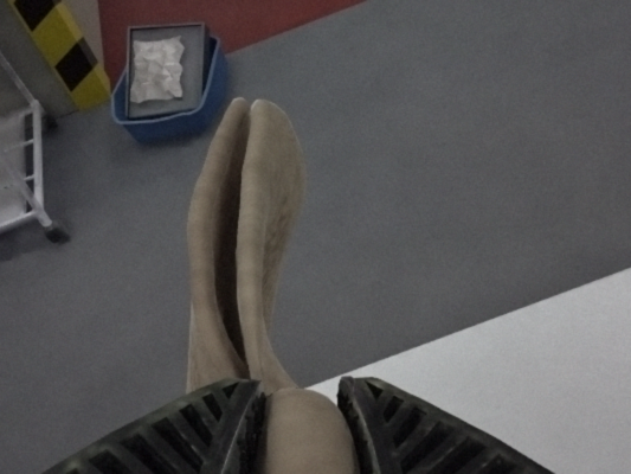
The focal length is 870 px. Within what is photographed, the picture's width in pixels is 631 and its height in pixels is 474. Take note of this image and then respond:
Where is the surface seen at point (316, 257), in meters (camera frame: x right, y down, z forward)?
(0.002, 0.040, 1.668)

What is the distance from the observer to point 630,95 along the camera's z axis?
170.9cm

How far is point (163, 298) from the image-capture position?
1709 millimetres

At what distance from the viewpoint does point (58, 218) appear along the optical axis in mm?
1942

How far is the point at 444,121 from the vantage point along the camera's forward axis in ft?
5.915

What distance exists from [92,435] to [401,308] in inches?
23.44

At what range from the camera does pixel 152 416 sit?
8.5cm

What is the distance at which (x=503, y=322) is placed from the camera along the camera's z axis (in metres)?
0.550

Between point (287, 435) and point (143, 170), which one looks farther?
point (143, 170)

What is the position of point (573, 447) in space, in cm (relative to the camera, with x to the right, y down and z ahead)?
(14.5, 11.8, 48.9)

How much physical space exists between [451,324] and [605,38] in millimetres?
754

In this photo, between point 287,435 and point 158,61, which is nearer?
point 287,435

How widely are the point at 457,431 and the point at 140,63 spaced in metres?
2.006

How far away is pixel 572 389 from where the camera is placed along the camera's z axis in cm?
51.0

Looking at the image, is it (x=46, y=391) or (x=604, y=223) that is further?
(x=46, y=391)

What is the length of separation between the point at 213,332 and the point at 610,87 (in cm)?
175.5

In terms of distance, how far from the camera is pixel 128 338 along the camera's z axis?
1.670 m
